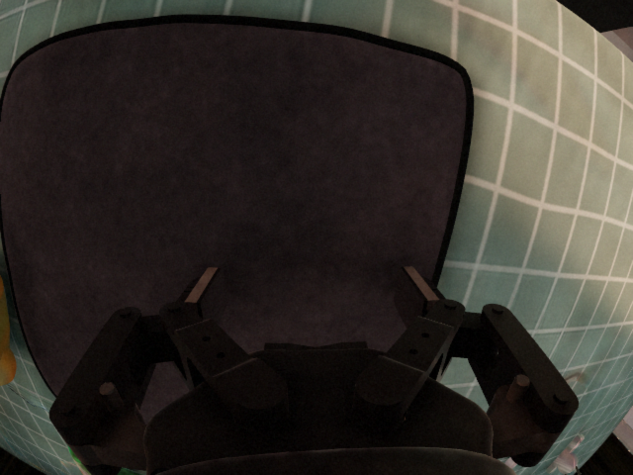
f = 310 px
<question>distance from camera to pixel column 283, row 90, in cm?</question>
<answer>13</answer>
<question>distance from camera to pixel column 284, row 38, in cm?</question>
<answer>12</answer>
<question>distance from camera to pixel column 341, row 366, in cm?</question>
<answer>8</answer>
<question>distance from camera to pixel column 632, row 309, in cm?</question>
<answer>20</answer>
